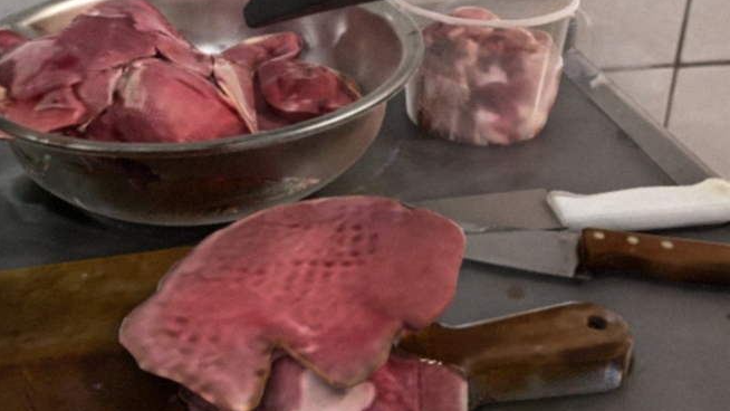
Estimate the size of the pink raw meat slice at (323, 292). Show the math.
Real span ≈ 17.2 cm
Opposite edges: (122, 344), (463, 257)
Span in the image = √((463 − 122)² + (344 − 257)²) = 352 px
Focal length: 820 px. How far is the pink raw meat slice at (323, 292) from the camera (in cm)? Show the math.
Distance = focal length × real span ÷ span in the image = 820 × 17.2 ÷ 352 = 40.1 cm
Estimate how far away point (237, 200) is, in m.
0.51
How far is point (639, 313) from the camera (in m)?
0.48
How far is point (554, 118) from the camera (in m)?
0.70
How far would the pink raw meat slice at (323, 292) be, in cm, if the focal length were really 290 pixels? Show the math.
Distance = focal length × real span ÷ span in the image = 290 × 17.2 ÷ 352 = 14.2 cm
